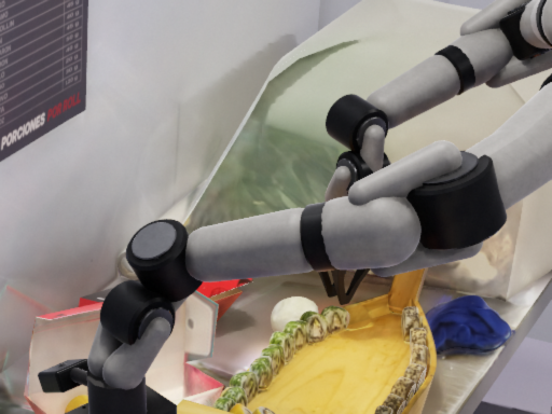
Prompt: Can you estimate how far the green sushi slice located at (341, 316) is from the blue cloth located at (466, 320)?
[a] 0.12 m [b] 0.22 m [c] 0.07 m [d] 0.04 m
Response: b

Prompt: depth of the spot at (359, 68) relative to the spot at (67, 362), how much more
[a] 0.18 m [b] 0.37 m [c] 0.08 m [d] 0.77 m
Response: d

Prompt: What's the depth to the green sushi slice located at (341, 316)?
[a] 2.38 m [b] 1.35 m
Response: a

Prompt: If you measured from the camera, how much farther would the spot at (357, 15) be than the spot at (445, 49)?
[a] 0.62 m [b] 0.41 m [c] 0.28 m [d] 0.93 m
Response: b

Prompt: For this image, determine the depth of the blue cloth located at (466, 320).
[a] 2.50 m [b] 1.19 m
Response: a

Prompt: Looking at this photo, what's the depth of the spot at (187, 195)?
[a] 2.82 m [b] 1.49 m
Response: a

